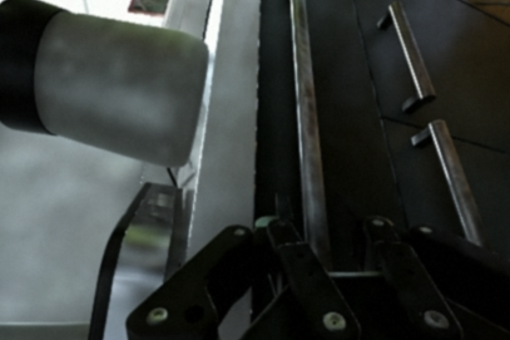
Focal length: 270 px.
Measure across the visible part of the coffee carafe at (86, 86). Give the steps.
Actual size ≈ 12.3 cm
Edge pixels: (74, 140), (103, 16)
Apparent size = √((103 − 74)² + (140 − 16)²) = 127 px
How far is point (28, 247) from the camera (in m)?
0.64
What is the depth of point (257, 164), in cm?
21.3
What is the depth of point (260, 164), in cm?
21.3
